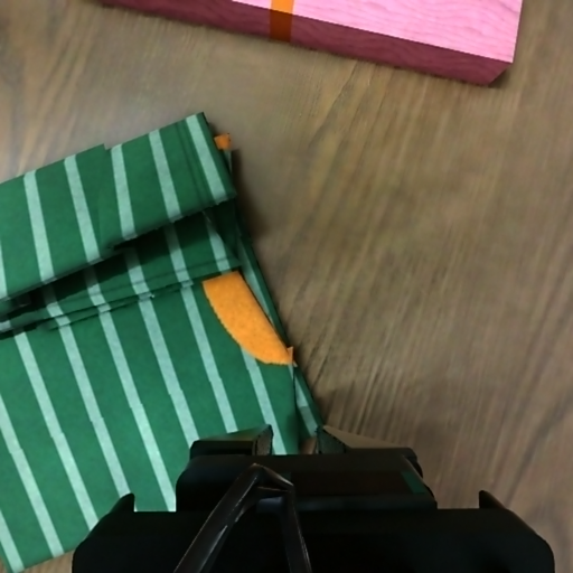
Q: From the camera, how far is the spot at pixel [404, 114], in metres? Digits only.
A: 0.189
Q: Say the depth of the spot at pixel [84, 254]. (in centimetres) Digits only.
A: 14.4
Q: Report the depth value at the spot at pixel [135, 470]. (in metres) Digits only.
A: 0.171
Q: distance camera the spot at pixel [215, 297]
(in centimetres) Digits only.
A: 17.3
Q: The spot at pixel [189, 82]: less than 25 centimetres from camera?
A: Yes.
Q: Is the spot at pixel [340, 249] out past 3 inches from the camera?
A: Yes.
